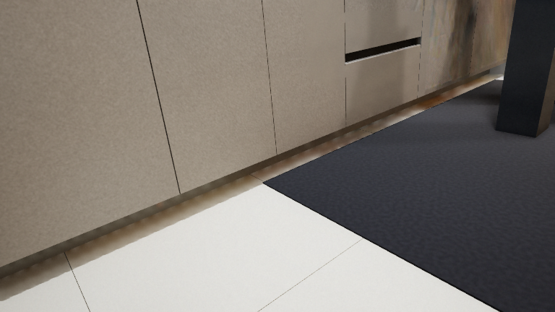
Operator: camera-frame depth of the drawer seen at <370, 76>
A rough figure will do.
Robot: 139 cm
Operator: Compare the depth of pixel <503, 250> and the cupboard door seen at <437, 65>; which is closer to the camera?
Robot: Pixel <503, 250>
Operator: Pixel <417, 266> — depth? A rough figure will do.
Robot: 77 cm
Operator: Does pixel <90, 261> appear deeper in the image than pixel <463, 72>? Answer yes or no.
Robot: No
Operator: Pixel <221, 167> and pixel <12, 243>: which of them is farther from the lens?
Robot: Pixel <221, 167>
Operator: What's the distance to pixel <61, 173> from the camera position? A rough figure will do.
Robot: 78 cm
